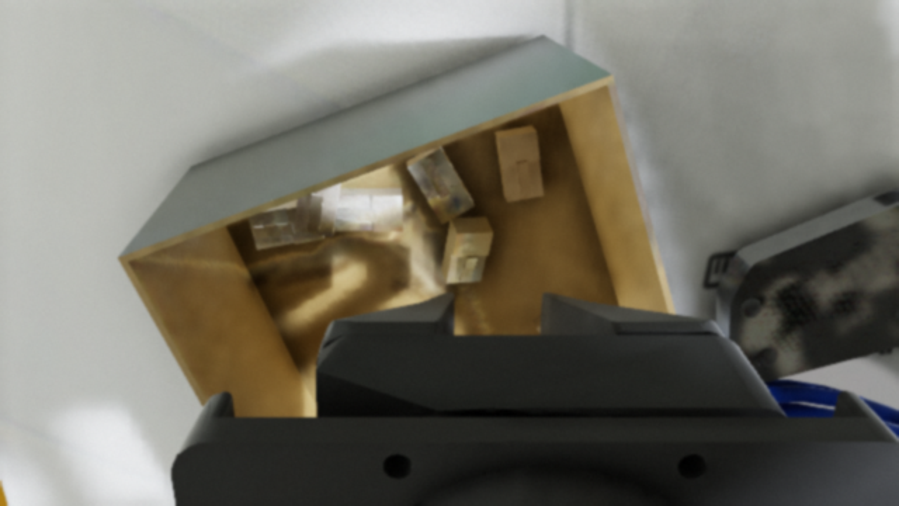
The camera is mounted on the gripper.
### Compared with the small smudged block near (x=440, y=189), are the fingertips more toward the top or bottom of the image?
The fingertips are closer to the bottom edge than the small smudged block near (x=440, y=189).

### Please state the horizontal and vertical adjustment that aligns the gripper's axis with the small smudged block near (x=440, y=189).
You'd move 0.016 metres left and 0.024 metres up.

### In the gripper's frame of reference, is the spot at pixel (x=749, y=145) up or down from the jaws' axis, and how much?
It's 0.032 metres up.

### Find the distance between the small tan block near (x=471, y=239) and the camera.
I'd estimate 0.238 metres.

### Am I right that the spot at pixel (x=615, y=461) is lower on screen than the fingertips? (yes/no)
Yes.

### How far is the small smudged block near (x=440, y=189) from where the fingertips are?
0.047 metres away.

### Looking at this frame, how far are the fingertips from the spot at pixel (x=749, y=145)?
Close to 0.107 metres.

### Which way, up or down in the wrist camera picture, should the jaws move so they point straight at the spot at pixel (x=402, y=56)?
Up, toward the spot at pixel (x=402, y=56).

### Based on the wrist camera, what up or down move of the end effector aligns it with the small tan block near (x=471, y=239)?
0.009 metres up in the wrist view.

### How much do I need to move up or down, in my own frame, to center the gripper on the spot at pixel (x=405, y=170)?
Go 0.027 metres up.

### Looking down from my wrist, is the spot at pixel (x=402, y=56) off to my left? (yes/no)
Yes.

